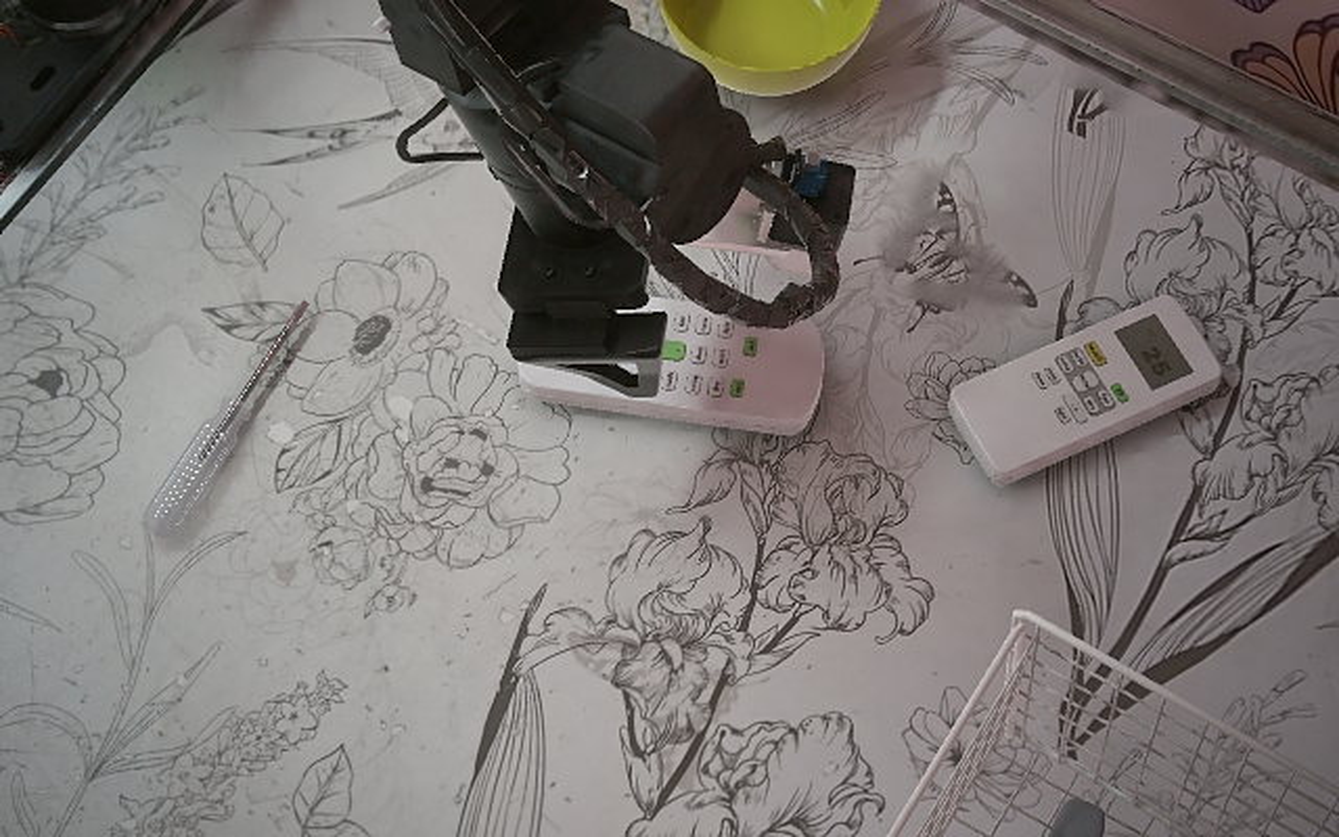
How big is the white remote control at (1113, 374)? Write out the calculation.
Real size ≈ 12.6 cm
Opposite edges: (966, 441), (1200, 336)
Size in the image = sqrt((1200 - 966)^2 + (441 - 336)^2) = 256 px
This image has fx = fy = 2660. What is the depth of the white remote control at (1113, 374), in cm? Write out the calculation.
Depth = focal length * real size / size in the image = 2660 * 12.6 / 256 = 130.9 cm
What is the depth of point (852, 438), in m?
1.250
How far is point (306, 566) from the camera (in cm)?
121.8
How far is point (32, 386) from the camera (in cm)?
126.0
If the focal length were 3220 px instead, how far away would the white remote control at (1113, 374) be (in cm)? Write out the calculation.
Depth = focal length * real size / size in the image = 3220 * 12.6 / 256 = 158.5 cm
